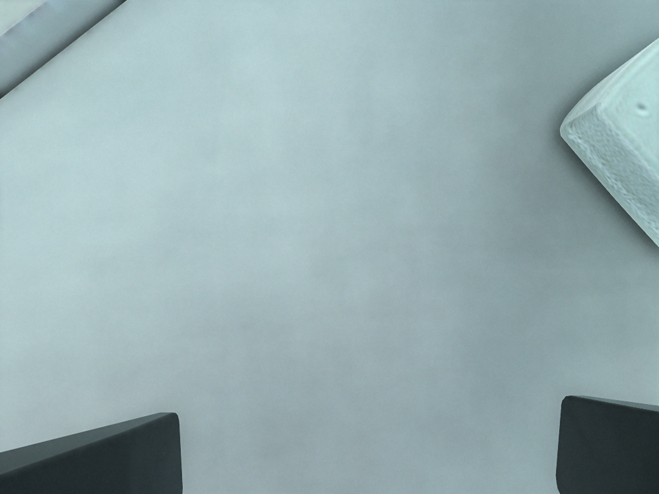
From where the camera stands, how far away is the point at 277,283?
4.60 inches

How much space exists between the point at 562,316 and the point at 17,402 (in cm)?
14.0

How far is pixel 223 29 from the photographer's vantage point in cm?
12.2

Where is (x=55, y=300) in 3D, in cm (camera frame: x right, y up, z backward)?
(-7.0, -1.4, -11.7)

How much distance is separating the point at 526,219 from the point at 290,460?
0.280 feet

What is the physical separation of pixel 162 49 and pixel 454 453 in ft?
0.423

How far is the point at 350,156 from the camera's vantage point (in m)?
0.119

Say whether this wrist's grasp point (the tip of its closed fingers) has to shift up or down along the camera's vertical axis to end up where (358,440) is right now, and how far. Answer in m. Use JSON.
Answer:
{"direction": "down", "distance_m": 0.019}

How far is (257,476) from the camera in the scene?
0.372 ft

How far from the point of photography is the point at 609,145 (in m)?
0.102

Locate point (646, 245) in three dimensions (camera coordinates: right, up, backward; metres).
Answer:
(0.081, 0.000, -0.117)

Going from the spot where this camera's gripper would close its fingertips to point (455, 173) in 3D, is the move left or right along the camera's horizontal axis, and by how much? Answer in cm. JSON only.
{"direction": "right", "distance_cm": 2.7}

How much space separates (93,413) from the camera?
0.115 meters

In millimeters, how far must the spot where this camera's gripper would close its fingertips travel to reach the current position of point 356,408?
49

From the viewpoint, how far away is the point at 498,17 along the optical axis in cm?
12.2

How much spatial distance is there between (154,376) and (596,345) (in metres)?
0.112

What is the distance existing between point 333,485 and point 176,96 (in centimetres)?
10.8

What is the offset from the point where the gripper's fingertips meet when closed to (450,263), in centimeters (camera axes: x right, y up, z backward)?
(2.5, 2.5, -5.0)

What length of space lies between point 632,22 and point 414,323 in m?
0.099

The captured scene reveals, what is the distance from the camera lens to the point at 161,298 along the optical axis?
117 millimetres

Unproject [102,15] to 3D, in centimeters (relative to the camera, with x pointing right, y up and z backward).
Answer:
(-6.1, 6.3, -12.3)

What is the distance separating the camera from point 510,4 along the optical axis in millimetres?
122
